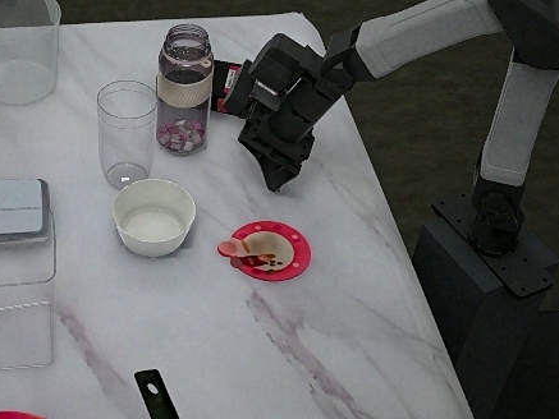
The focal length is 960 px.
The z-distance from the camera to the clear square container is four feet.
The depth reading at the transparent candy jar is five feet.
